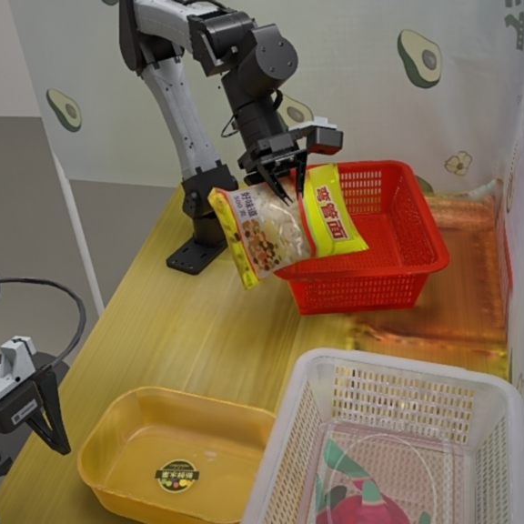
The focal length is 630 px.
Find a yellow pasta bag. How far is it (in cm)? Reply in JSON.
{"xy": [305, 231], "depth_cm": 81.2}
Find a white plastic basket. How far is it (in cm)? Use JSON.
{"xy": [497, 402], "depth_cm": 70.3}
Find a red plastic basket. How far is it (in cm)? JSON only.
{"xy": [317, 277], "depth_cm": 88.0}
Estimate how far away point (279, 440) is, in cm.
66.0
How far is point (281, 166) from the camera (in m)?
0.82
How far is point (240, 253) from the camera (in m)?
0.81
